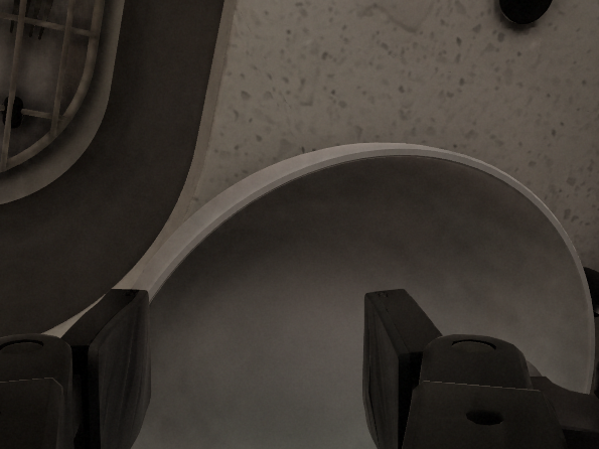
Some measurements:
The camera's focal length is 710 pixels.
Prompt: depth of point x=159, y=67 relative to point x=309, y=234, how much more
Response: around 3.2 in

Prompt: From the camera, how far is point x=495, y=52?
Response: around 11.5 in

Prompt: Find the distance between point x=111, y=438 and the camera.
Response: around 3.9 in

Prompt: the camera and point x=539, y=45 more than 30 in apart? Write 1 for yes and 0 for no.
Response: 0

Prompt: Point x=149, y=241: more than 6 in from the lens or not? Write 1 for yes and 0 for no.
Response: 1

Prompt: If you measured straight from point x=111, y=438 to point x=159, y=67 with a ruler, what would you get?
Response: around 11.0 in

